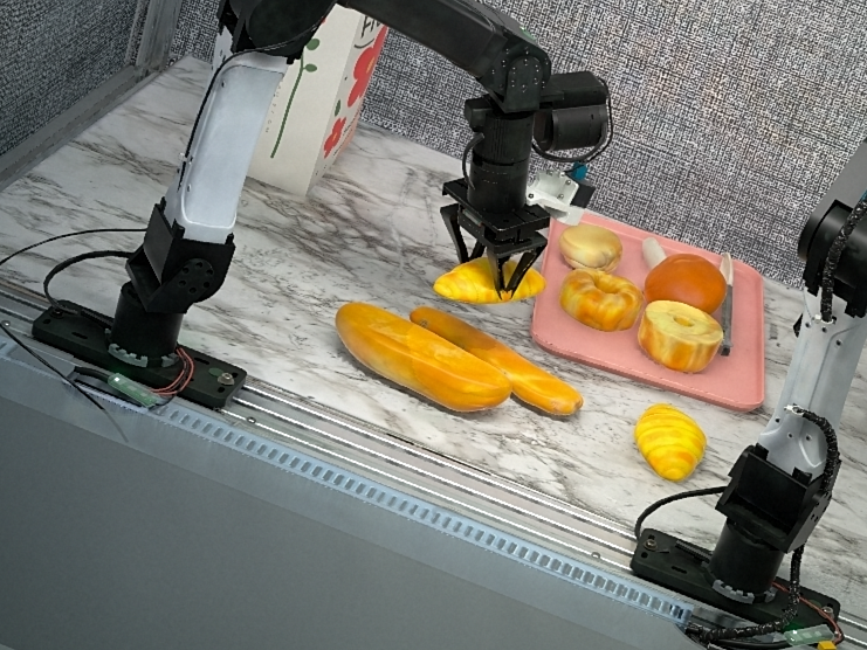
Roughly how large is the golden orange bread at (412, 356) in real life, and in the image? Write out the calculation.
Real span: about 19.2 cm
Endpoints: (335, 318), (503, 402)
Span in the image = sqrt((503 - 335)^2 + (402 - 318)^2) = 188 px
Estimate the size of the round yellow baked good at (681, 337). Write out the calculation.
Real span: about 8.9 cm
Endpoints: (642, 318), (714, 354)
Span in the image = sqrt((714 - 642)^2 + (354 - 318)^2) = 80 px
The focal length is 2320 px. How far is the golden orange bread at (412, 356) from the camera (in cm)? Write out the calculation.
Distance from the camera = focal length * real span / span in the image = 2320 * 19.2 / 188 = 236.9 cm
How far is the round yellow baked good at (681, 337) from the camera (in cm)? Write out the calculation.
Distance from the camera = focal length * real span / span in the image = 2320 * 8.9 / 80 = 258.1 cm
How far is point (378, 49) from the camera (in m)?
2.658
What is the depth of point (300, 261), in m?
2.508
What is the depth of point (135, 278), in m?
2.174
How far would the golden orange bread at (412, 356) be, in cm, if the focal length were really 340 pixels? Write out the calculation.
Distance from the camera = focal length * real span / span in the image = 340 * 19.2 / 188 = 34.7 cm
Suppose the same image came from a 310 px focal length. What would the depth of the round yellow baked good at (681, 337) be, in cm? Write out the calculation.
Distance from the camera = focal length * real span / span in the image = 310 * 8.9 / 80 = 34.5 cm
